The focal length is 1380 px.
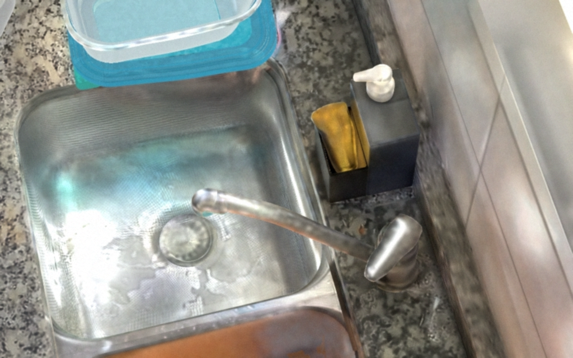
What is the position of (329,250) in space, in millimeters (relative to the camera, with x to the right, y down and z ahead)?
(50, 84, 1612)

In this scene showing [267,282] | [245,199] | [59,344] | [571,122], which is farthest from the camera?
[267,282]

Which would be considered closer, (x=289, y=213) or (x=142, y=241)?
(x=289, y=213)

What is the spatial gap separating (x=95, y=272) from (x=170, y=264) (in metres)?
0.097

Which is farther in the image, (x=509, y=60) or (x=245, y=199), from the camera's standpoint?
(x=245, y=199)

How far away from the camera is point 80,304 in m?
1.738

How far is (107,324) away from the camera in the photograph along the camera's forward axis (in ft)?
5.673

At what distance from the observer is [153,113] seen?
5.858ft

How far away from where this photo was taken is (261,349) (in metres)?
1.649

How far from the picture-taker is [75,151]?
5.949 feet

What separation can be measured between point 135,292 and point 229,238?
139 mm

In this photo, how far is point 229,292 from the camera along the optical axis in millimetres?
1746

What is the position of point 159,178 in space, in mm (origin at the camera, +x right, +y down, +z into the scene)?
(-168, -1, 1820)

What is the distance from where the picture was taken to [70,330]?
1.709m

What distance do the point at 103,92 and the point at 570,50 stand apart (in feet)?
2.265

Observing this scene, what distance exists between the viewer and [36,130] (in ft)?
5.694

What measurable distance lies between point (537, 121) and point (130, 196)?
74.8cm
